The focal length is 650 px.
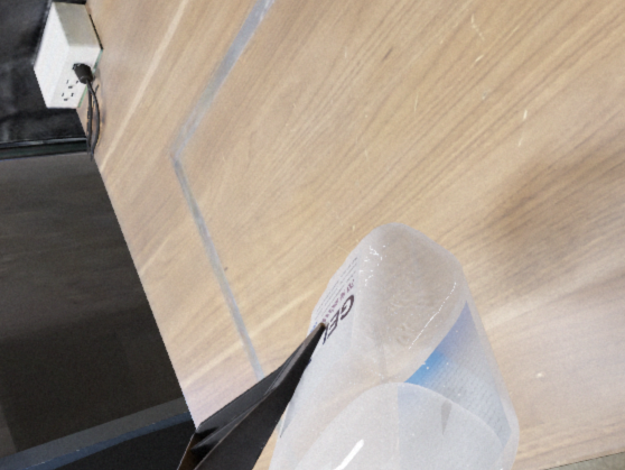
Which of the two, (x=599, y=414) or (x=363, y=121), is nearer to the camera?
(x=599, y=414)

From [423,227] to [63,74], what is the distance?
637 millimetres

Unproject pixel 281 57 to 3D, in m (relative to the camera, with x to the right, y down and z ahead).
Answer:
(-0.027, -0.160, 0.623)

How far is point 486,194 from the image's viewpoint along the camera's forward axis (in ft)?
1.508

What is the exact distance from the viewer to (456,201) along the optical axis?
482 millimetres

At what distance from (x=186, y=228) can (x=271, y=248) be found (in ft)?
0.596

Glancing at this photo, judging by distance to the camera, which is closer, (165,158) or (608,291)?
(608,291)

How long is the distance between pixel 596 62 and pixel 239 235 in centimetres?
43.8

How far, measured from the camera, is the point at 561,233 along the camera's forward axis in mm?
416

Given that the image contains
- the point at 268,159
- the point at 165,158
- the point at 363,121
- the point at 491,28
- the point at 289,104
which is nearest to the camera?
the point at 491,28

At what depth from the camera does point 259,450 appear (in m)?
0.246

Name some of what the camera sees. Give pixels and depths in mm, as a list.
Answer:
- white power outlet box [70,60]: 918 mm
- large plastic dispenser [395,313]: 233 mm

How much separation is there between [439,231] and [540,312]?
0.336 ft

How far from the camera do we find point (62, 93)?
0.979 m

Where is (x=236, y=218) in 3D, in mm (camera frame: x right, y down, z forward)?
(-81, -17, 729)

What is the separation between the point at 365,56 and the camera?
1.759 ft

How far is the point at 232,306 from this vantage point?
769mm

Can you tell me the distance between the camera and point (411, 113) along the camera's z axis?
0.506m
